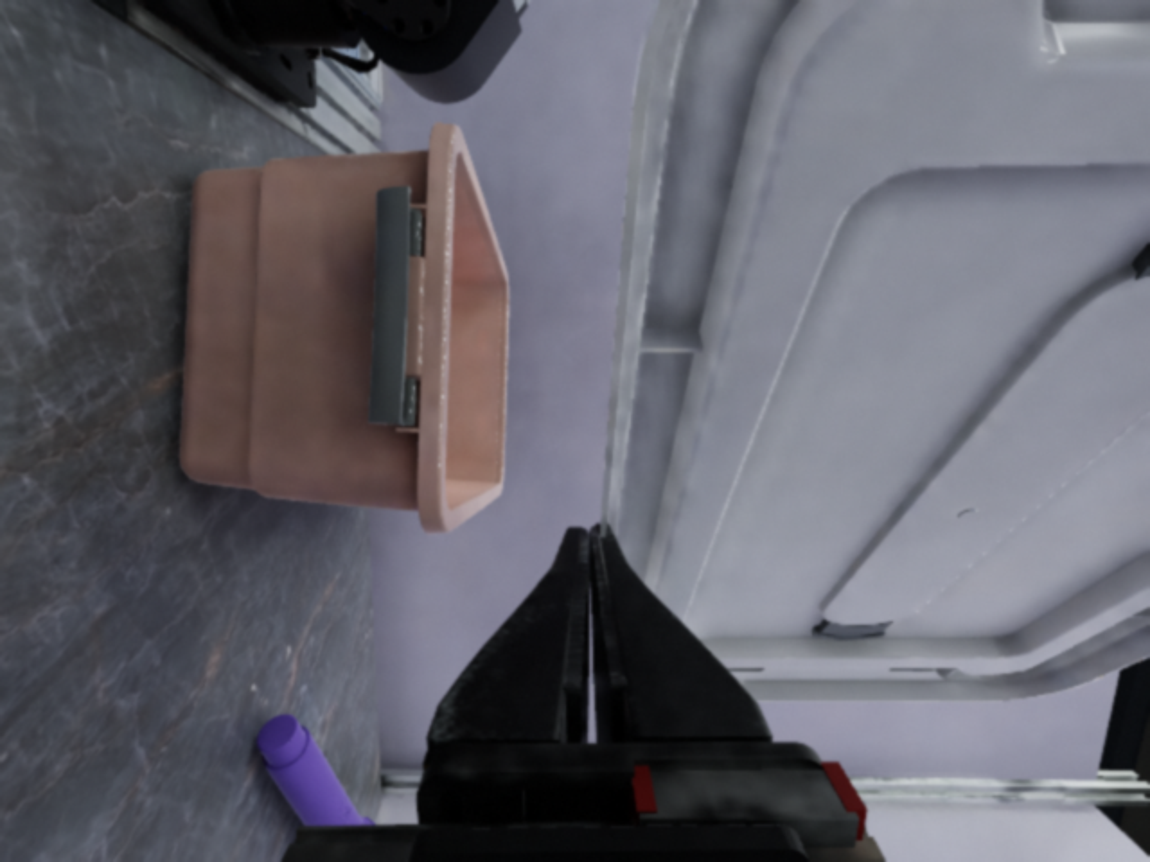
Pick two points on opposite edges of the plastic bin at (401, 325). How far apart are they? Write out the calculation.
True size ≈ 18.0 cm
Opposite edges: (340, 504), (351, 154)
Size in pixels = √((351 − 340)² + (504 − 154)²) = 350 px
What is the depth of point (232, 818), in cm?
36.1
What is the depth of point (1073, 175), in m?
0.091
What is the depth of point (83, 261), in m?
0.239
